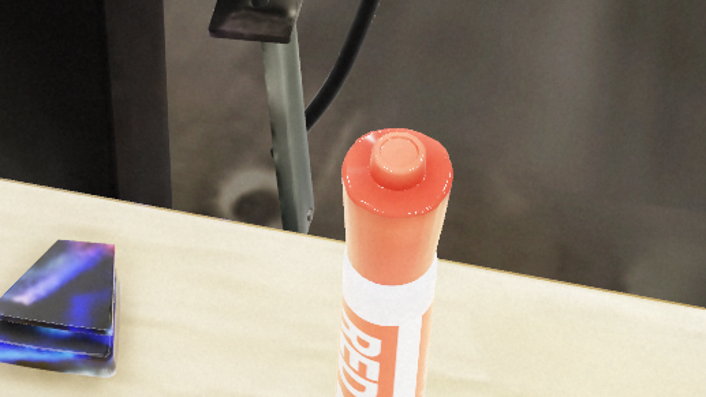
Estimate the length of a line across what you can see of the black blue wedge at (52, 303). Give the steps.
Real size ≈ 2.8 cm
Edges: (46, 370), (58, 240)
Size in the image = sqrt((58 - 46)^2 + (370 - 240)^2) = 131 px
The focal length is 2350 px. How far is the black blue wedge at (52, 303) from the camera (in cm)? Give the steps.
Depth = focal length * real size / size in the image = 2350 * 2.8 / 131 = 50.2 cm
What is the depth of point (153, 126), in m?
0.99
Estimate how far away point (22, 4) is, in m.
0.90
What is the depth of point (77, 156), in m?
0.97
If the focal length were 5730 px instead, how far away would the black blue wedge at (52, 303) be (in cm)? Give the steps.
Depth = focal length * real size / size in the image = 5730 * 2.8 / 131 = 122.5 cm
